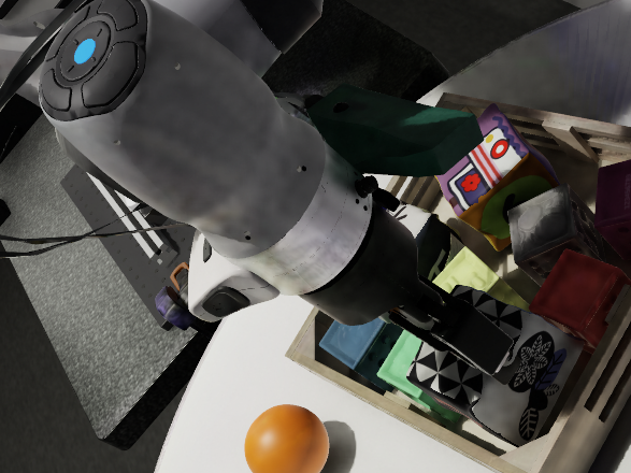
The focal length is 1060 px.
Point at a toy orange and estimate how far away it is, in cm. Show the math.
Location: (274, 457)
Endpoints: (244, 446), (328, 446)
Size in the image = 328 - 244 = 84 px
Actual size ≈ 7.1 cm
Depth = focal length × actual size / size in the image = 1060 × 7.1 / 84 = 89.6 cm
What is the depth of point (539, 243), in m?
0.813
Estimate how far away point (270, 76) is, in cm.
140.6
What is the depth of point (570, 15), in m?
1.001
